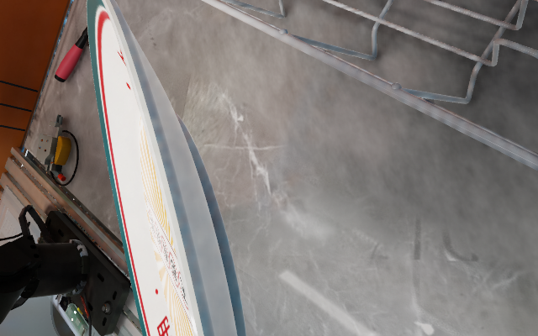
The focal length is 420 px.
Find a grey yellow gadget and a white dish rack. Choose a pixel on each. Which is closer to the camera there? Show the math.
Grey yellow gadget: at (55, 149), depth ≈ 59.2 cm
White dish rack: at (519, 154), depth ≈ 17.3 cm
Compare the depths: 17.3 < 59.2
Closer to the camera: white dish rack
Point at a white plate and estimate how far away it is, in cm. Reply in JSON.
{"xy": [165, 178], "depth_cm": 6.5}
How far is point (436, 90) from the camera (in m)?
0.311
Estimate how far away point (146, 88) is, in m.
0.071
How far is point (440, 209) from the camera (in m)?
0.299
